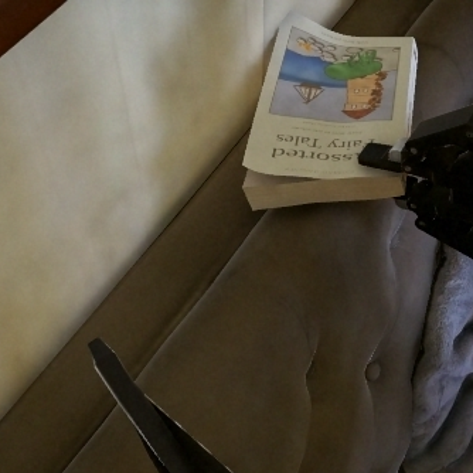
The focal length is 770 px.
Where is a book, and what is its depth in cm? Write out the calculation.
Position in the image: (349, 78)
Endpoints: (256, 109), (411, 123)
Size in pixels = √((411 − 256)² + (123 − 109)²) = 156 px
Real size ≈ 13.0 cm
Distance from the camera = focal length × real size / size in pixels = 770 × 13.0 / 156 = 64.2 cm
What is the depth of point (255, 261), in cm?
62.5
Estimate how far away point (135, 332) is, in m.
0.640
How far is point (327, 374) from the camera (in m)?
0.688
